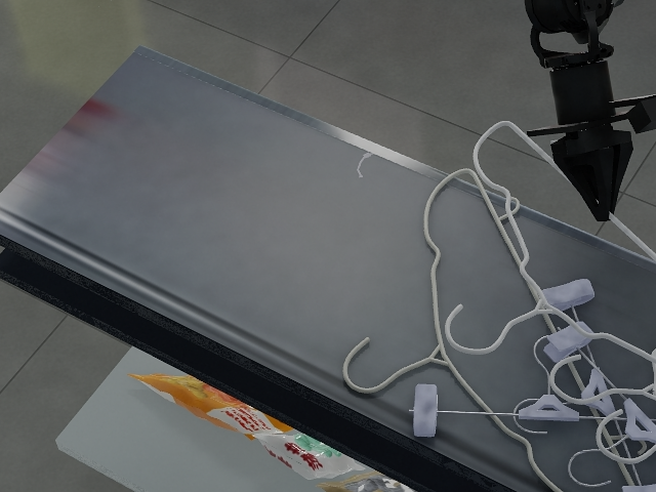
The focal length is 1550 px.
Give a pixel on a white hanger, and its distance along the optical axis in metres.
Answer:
[601, 426], 1.463 metres

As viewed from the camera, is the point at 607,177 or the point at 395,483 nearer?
the point at 607,177

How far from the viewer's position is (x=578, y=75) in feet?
4.873

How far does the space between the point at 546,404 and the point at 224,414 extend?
64.0cm

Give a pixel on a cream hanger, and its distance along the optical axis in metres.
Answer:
[355, 350], 1.579 metres

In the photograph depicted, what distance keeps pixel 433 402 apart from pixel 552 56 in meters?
0.360

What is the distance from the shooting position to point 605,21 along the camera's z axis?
59.77 inches

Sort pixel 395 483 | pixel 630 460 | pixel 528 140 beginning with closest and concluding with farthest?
pixel 630 460
pixel 528 140
pixel 395 483

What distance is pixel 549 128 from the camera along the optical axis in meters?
1.489

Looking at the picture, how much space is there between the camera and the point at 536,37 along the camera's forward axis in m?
1.532

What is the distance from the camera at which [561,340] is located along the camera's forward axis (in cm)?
153.5

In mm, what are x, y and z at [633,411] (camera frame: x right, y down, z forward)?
(295, 160, 1493)

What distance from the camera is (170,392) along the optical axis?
6.858 feet

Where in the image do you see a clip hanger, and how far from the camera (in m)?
[566,339], 1.537 m

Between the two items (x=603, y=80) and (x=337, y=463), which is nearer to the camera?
(x=603, y=80)

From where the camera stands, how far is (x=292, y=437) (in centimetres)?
201.0

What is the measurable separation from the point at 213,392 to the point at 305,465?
0.174 meters

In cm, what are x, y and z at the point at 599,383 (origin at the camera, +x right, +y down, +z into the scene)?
(26.7, 13.6, 152.6)

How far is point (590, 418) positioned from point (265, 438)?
24.27 inches

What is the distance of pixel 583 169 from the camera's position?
5.065 ft
